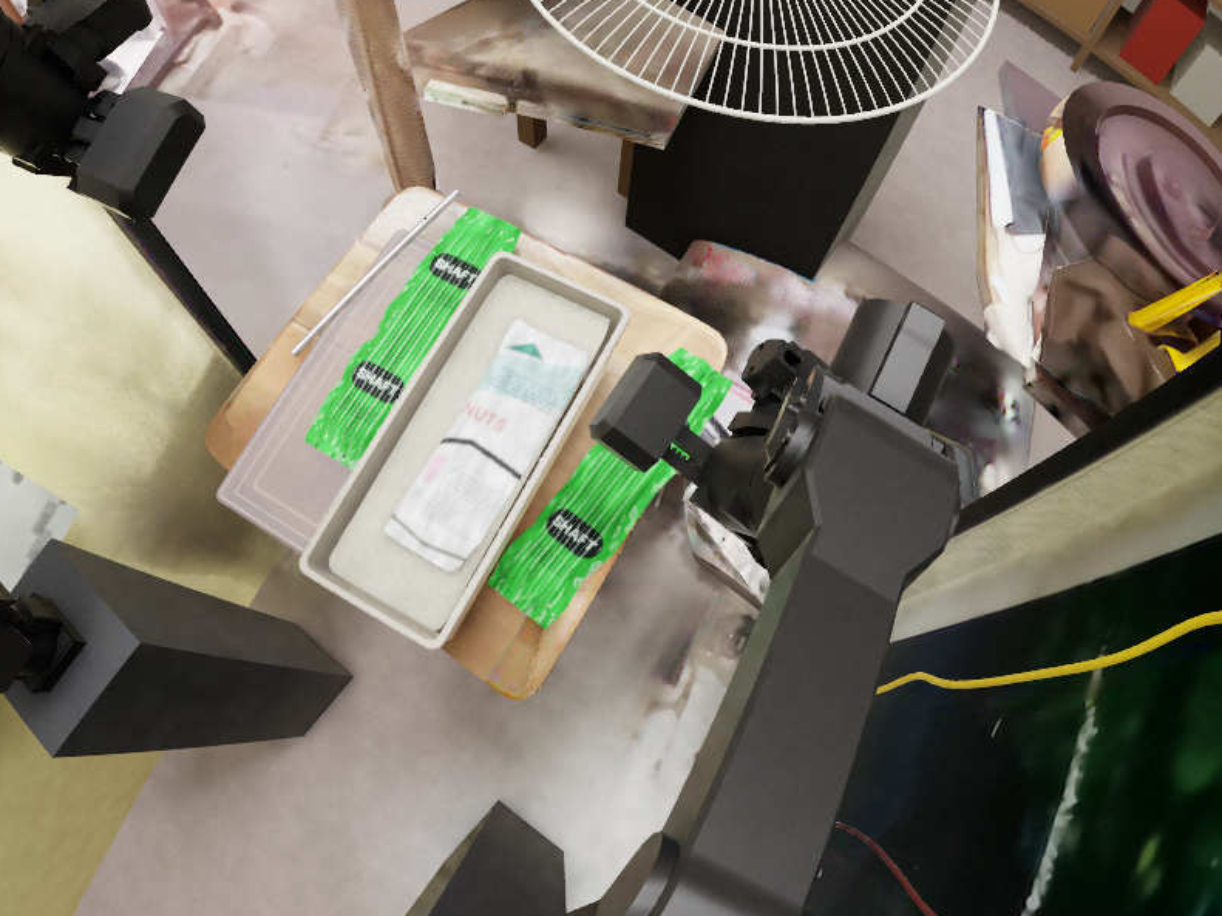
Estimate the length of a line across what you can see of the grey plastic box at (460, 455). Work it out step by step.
True size ~ 28.0 cm
Edge pixels: (367, 612), (568, 278)
Size in pixels = sqrt((568 - 367)**2 + (612 - 278)**2) = 390 px
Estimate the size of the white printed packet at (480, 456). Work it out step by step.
True size ~ 18.1 cm
Edge pixels: (419, 554), (555, 339)
Size in pixels = sqrt((555 - 419)**2 + (554 - 339)**2) = 254 px
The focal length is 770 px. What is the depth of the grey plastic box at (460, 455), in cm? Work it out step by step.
Depth = focal length * true size / size in pixels = 770 * 28.0 / 390 = 55.3 cm
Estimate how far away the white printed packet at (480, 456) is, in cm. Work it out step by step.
Depth = focal length * true size / size in pixels = 770 * 18.1 / 254 = 54.9 cm
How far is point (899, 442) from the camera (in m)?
0.267
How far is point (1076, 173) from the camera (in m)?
0.398
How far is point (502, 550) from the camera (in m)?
0.588
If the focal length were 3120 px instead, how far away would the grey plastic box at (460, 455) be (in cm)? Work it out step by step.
Depth = focal length * true size / size in pixels = 3120 * 28.0 / 390 = 224.0 cm
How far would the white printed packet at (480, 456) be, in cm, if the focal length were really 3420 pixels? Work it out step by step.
Depth = focal length * true size / size in pixels = 3420 * 18.1 / 254 = 243.7 cm
